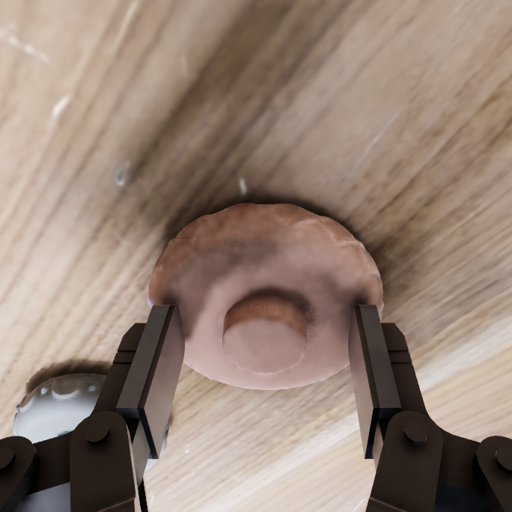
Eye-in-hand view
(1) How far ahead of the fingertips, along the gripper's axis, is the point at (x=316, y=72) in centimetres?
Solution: approximately 2.1 cm
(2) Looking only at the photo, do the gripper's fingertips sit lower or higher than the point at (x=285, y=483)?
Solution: higher
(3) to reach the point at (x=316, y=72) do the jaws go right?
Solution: yes
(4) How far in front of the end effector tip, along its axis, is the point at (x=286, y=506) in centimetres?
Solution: approximately 2.3 cm
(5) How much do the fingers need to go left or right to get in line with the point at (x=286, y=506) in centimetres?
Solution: right by 0.6 cm
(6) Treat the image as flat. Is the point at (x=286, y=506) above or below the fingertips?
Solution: below
